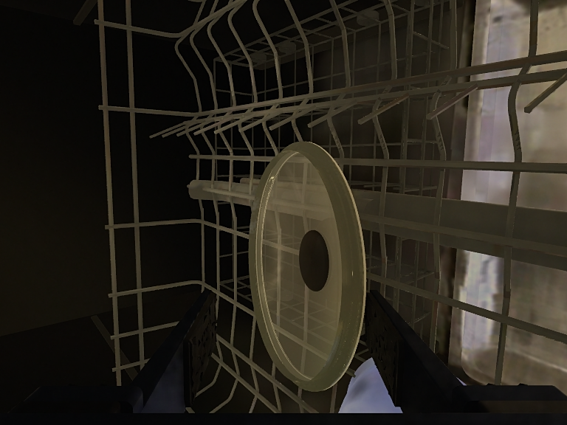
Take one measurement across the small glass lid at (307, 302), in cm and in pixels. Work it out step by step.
Real size ≈ 14.8 cm
Opposite edges: (307, 141), (307, 390)
Size in the image = 390 - 141 = 249 px
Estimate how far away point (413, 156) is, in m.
0.601
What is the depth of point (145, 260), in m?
0.778
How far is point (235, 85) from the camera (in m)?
0.858
